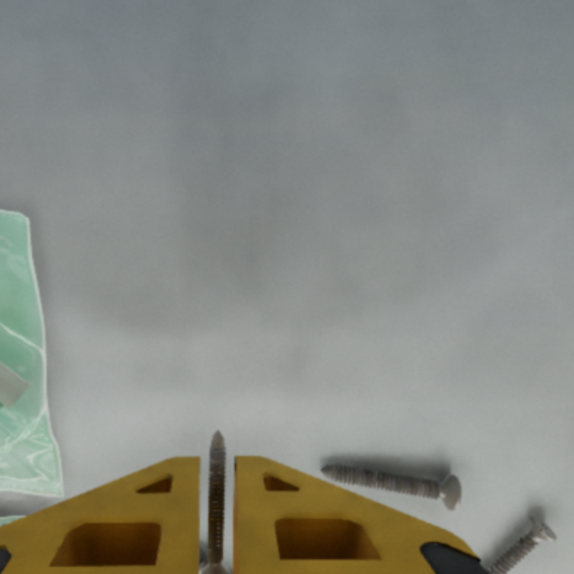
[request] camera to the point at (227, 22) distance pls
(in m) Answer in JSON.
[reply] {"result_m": 0.089}
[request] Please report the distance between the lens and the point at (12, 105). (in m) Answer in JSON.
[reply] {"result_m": 0.087}
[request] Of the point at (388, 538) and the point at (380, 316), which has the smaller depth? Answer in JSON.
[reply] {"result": "point at (388, 538)"}
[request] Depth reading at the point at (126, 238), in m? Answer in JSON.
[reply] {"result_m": 0.096}
